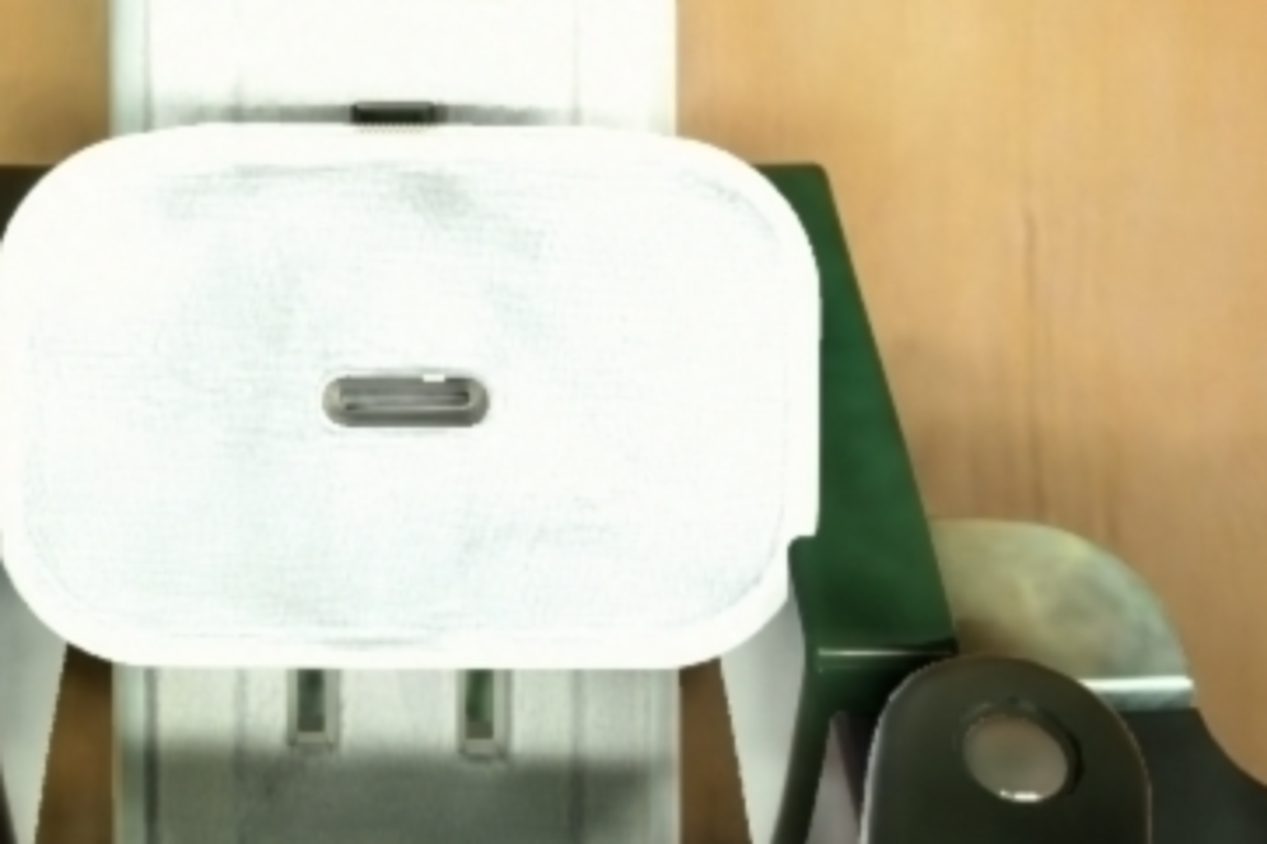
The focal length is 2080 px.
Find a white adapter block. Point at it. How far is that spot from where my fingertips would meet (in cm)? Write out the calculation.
Where the fingertips would meet: at (396, 263), depth ~ 13.6 cm
White adapter block: at (278, 404), depth ~ 10.5 cm
Forward = object depth - fingertip depth = 10.5 - 13.6 = -3.1 cm
Right of the fingertips ~ -0.6 cm
Down from the fingertips ~ 0.5 cm
Distance = sqrt(forward**2 + right**2 + down**2) = sqrt((-3.1)**2 + (-0.6)**2 + 0.5**2) = 3.2 cm
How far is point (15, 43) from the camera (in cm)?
18.2
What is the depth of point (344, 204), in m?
0.10
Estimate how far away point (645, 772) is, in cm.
15.5
